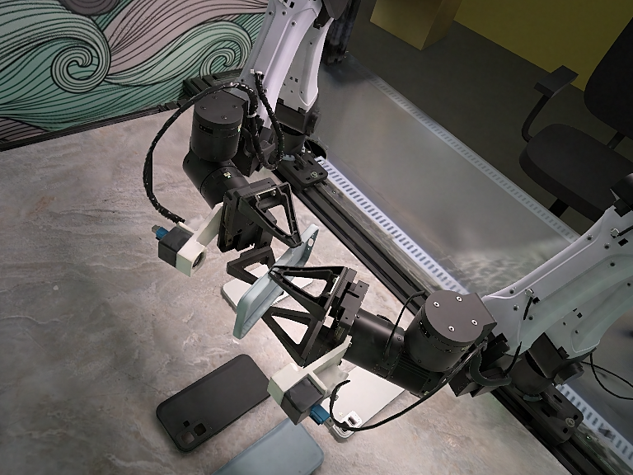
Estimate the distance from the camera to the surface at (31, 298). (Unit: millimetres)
724
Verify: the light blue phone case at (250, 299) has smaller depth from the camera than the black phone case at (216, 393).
yes
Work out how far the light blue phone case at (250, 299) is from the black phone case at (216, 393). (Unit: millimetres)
243
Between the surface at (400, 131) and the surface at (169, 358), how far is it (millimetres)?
795
